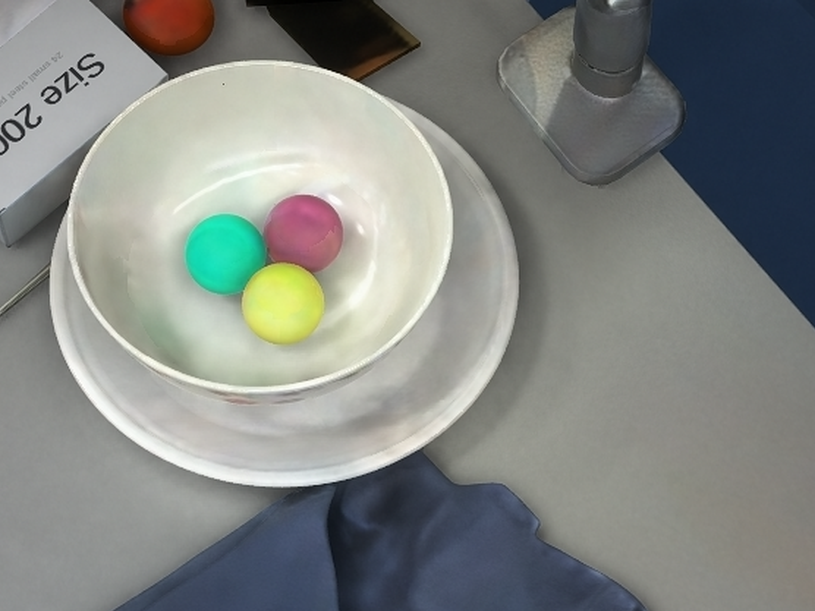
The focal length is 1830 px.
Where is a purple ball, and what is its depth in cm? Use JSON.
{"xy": [292, 236], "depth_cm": 87.6}
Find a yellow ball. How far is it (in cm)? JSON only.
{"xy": [290, 305], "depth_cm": 85.9}
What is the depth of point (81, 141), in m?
0.916
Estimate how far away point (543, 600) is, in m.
0.835
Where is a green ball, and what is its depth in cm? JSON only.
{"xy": [210, 248], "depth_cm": 87.0}
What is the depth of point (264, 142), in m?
0.918
